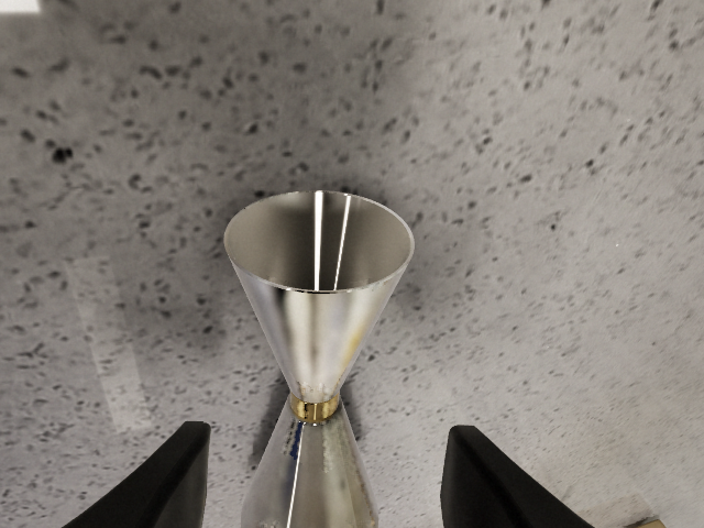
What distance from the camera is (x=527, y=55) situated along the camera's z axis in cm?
13.1

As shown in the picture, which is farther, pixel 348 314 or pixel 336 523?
pixel 336 523

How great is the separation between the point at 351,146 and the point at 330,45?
0.081ft

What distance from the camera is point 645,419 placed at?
0.288 meters

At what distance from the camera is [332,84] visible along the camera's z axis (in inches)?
4.70

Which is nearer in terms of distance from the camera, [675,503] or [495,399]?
[495,399]

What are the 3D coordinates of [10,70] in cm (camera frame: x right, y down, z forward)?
(-6.3, -3.6, 9.8)

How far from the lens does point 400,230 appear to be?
0.123 metres

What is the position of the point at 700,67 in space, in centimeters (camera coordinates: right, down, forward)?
(10.0, -5.6, 15.2)

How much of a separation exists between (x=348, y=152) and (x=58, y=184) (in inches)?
2.56

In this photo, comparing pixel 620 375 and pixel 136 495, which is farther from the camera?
pixel 620 375

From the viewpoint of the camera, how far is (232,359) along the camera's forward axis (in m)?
0.160

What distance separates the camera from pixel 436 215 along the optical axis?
152 millimetres

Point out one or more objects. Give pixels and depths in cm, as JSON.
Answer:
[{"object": "silver metal jigger", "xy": [306, 281], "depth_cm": 14.0}]

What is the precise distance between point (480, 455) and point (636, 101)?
4.43 inches

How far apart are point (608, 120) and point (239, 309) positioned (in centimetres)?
11.9

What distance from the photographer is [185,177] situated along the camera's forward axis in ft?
0.398

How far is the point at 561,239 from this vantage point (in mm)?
177
